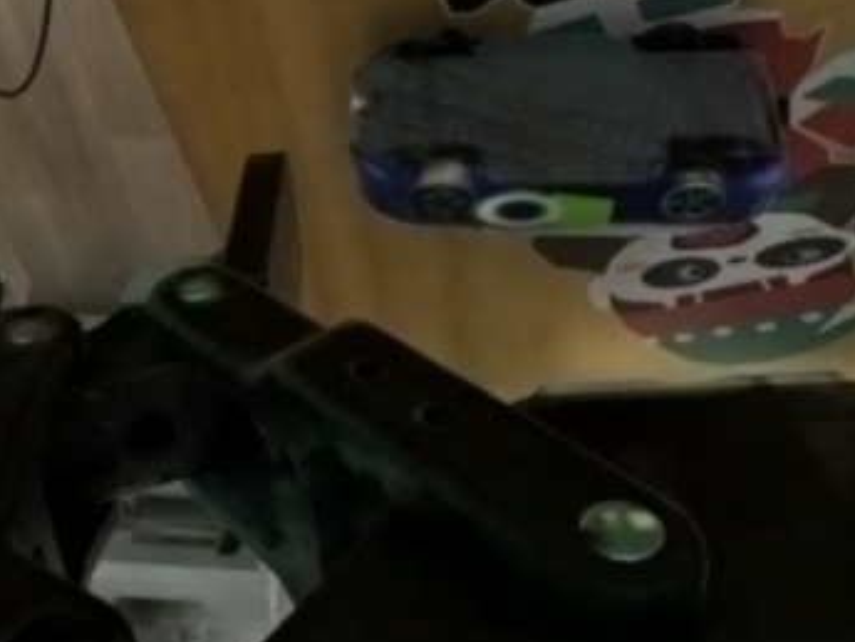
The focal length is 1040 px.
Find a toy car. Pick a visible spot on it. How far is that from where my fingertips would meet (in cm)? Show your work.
Where the fingertips would meet: pixel (563, 154), depth ≈ 17.0 cm
Toy car: pixel (628, 115), depth ≈ 16.3 cm
Ahead = object depth - fingertip depth = 16.3 - 17.0 = -0.7 cm
Right of the fingertips ≈ 0.9 cm
Down from the fingertips ≈ -0.6 cm
Distance = √(ahead² + right² + down²) = √((-0.7)² + 0.9² + (-0.6)²) = 1.3 cm
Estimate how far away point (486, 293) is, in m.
0.252
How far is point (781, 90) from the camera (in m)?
0.185
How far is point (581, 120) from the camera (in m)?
0.164
